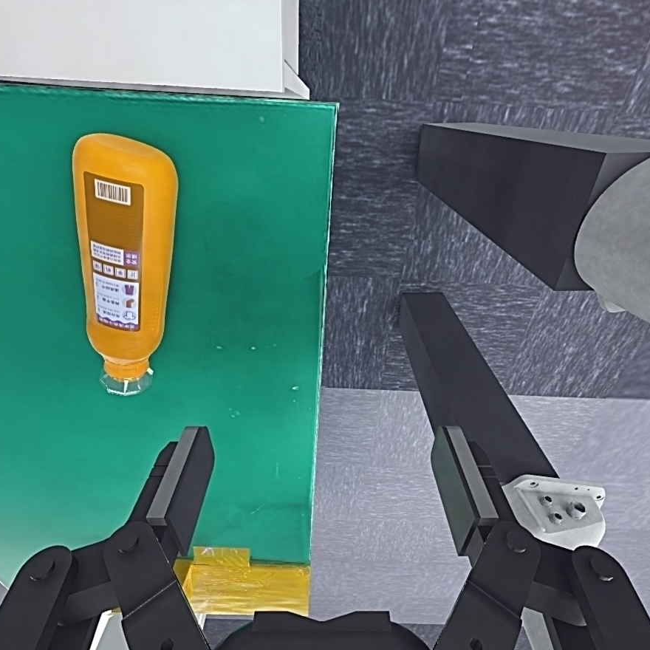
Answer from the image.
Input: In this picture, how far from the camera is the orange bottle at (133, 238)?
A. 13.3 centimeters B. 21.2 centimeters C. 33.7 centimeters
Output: C. 33.7 centimeters
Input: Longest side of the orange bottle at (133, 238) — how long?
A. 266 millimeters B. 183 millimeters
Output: A. 266 millimeters
